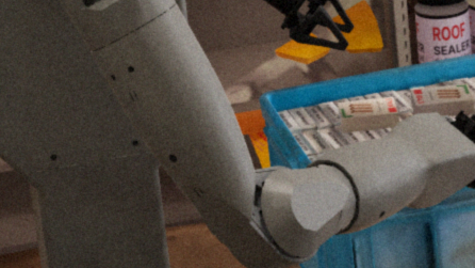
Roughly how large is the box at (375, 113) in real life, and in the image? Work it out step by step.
Actual span ≈ 9.1 cm
Edge pixels: (339, 118), (398, 111)
Span in the image = √((398 − 339)² + (118 − 111)²) = 59 px
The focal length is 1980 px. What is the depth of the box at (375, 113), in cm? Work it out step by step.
Distance = focal length × actual span ÷ span in the image = 1980 × 9.1 ÷ 59 = 305.4 cm
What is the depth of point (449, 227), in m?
2.864
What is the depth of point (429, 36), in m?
3.909
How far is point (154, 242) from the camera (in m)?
2.560
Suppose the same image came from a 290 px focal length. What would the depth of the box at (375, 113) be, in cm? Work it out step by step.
Distance = focal length × actual span ÷ span in the image = 290 × 9.1 ÷ 59 = 44.7 cm
